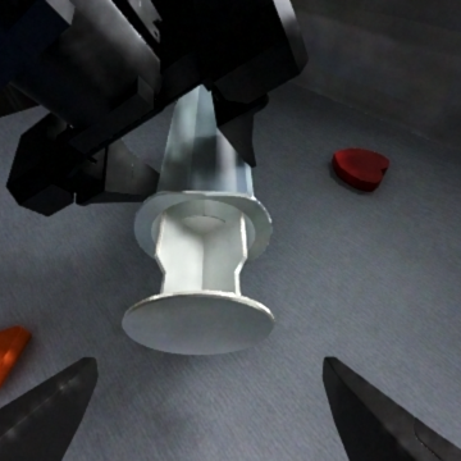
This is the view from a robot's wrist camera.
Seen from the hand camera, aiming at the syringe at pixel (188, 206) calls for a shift up.
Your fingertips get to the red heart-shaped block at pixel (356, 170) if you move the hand 5.8 inches to the right, 2.8 inches up and 8.8 inches forward.
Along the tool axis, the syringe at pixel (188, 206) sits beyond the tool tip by 3.2 inches.
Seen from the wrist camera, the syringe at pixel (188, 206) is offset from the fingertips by 0.7 inches to the left.
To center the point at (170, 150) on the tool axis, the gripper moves 1.3 inches to the left and 3.4 inches up.
